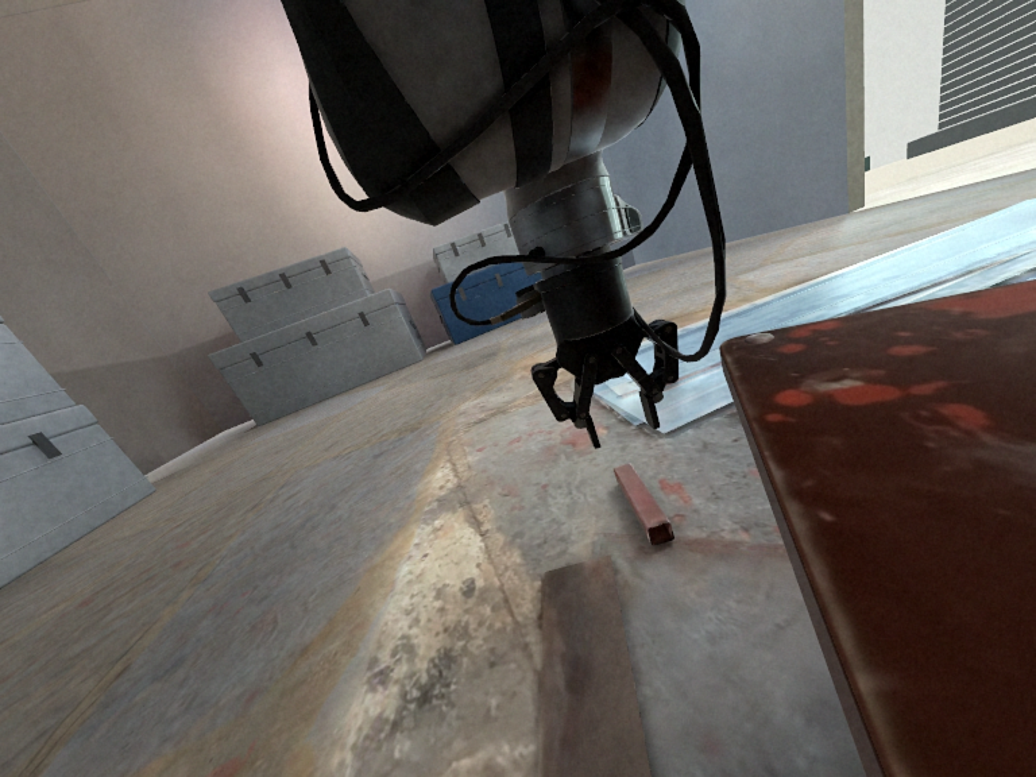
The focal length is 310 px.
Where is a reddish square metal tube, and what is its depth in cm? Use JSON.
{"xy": [644, 503], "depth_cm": 34.1}
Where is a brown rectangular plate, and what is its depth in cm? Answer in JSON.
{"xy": [573, 642], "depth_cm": 26.2}
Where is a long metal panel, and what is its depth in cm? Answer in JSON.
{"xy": [1005, 256], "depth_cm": 57.7}
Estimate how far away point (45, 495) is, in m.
1.103
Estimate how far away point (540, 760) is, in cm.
20.6
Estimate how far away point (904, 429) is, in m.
0.106
